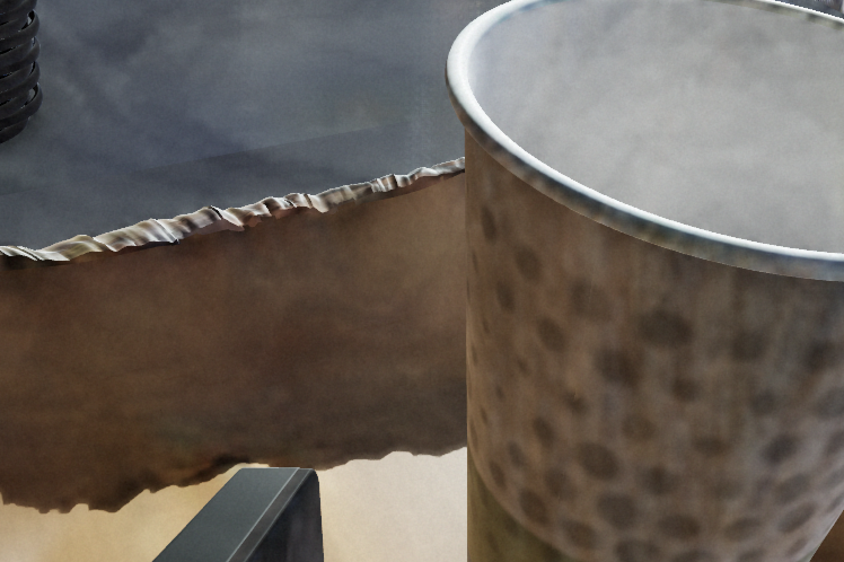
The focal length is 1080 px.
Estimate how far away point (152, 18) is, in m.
0.47
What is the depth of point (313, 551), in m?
0.10
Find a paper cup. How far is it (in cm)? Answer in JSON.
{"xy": [781, 319], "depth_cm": 13.0}
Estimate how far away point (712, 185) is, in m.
0.20
